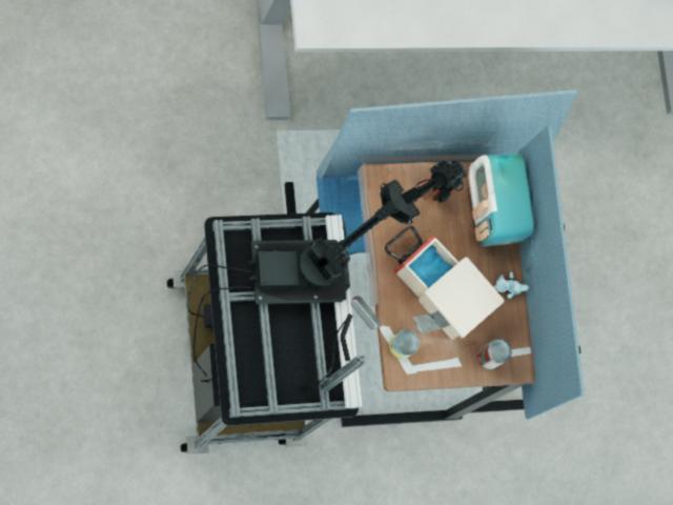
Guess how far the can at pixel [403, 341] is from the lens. roughly 13 ft
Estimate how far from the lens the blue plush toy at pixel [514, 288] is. roughly 14 ft
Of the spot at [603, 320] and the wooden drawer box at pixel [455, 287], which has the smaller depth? the wooden drawer box at pixel [455, 287]
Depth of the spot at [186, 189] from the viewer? roughly 16 ft
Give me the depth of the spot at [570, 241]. roughly 17 ft
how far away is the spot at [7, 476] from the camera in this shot roughly 15 ft
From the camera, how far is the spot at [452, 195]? roughly 14 ft
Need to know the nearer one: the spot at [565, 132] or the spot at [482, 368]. the spot at [482, 368]
